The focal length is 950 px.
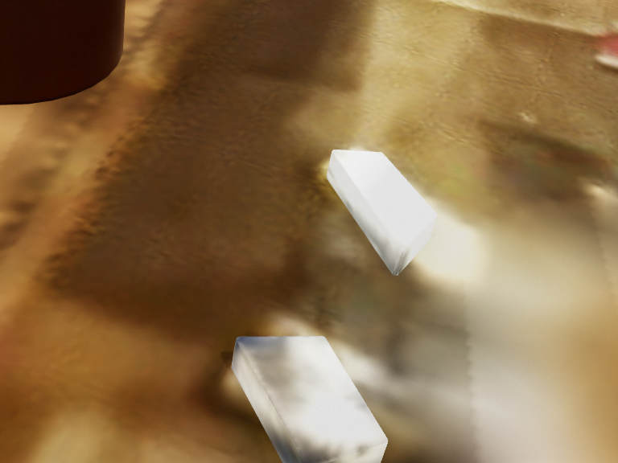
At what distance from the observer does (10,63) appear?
12.49 inches

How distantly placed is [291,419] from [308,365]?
18 millimetres

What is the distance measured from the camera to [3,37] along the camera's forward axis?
1.018 ft

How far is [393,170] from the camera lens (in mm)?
313

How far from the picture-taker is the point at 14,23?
0.309 metres

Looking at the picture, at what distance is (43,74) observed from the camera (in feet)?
1.066

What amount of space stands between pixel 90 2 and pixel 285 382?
0.160 m

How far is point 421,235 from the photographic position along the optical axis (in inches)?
11.56

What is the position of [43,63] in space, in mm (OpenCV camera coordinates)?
(-90, -57, 322)

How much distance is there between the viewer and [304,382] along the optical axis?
235mm

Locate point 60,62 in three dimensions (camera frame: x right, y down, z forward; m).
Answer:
(-0.085, -0.058, 0.326)

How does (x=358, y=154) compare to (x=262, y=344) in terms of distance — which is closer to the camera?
(x=262, y=344)

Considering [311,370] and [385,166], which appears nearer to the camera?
[311,370]

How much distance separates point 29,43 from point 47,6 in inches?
0.56

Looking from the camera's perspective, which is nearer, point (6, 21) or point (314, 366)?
point (314, 366)

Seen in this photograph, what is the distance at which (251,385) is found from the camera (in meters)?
0.239

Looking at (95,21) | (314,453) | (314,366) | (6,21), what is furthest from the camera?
(95,21)

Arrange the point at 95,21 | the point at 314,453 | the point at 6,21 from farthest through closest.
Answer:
the point at 95,21
the point at 6,21
the point at 314,453

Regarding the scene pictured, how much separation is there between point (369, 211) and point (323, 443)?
9.6 cm

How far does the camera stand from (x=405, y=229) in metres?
0.291

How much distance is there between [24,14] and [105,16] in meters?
0.033

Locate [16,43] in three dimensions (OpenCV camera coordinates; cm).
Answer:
(-9.7, -6.2, 31.3)
